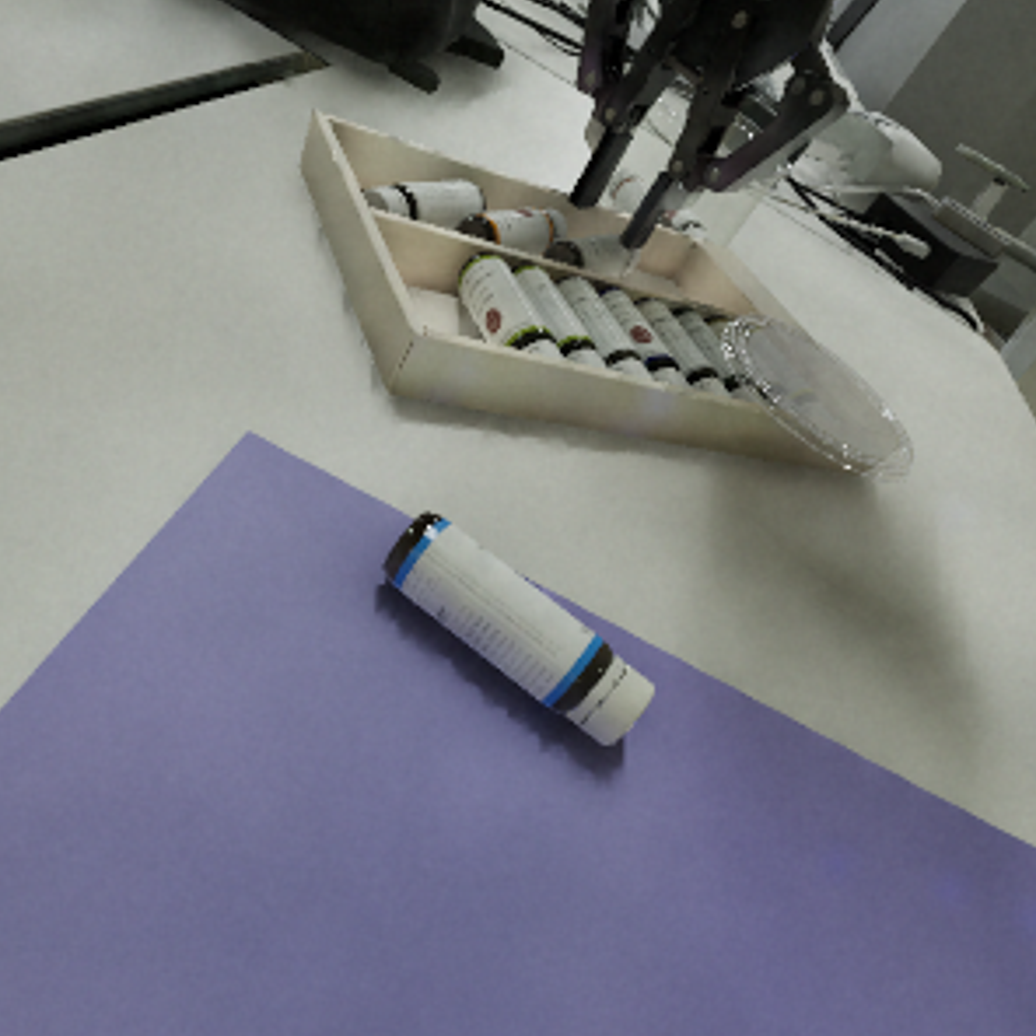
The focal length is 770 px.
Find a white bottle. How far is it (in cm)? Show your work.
Pixel: (435, 554)
Edge pixels: (399, 536), (594, 688)
Size in pixels = √((594 − 399)² + (688 − 536)²) = 247 px
Physical size ≈ 6.6 cm
Depth = focal length × physical size ÷ size in pixels = 770 × 6.6 ÷ 247 = 20.6 cm
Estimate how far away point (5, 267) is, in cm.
24.8
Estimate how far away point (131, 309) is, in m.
0.260
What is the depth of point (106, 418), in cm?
22.4
